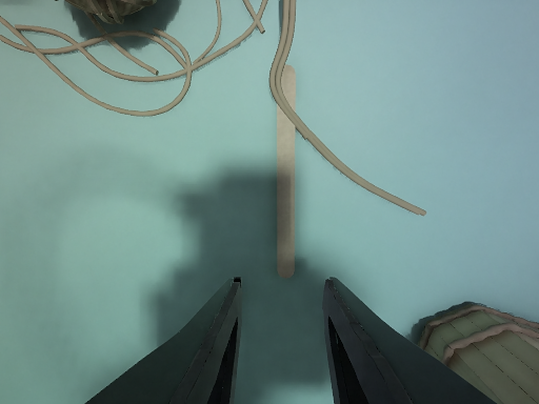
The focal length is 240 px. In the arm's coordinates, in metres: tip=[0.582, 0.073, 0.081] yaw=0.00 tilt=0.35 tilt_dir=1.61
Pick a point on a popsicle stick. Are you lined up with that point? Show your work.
Popsicle stick: at (283, 246)
Spot straight below the gripper: (281, 257)
Error right in the image ~ 0.001 m
Error up in the image ~ 0.006 m
Image right, in the arm's axes = (cos(yaw), sin(yaw)) = (cos(0.00), sin(0.00)) = (1.000, 0.000)
Image up, in the arm's axes = (-sin(yaw), cos(yaw)) = (0.000, 1.000)
Move = error right * image right + error up * image up = 0.001 * (1.000, 0.000) + 0.006 * (0.000, 1.000) = (0.001, 0.006) m
Goal = tip + move = (0.582, 0.073) + (0.001, 0.006) = (0.583, 0.079) m
Length of the move = sqrt(0.001**2 + 0.006**2) = 0.006 m
Lined up (within 0.02 m)? 0.006 < 0.02, so yes
